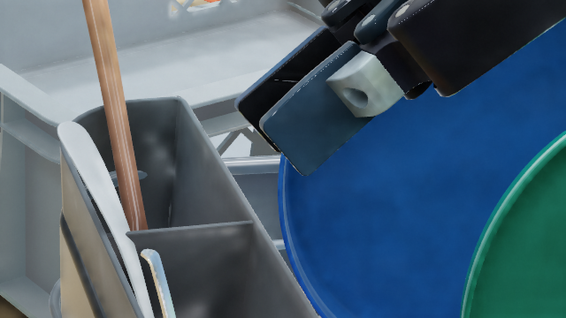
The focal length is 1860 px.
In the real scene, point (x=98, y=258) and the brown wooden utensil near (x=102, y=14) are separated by 134 mm, point to point.
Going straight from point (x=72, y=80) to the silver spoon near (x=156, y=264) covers 576 mm.
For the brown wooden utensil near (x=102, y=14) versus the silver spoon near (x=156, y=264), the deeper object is the brown wooden utensil.
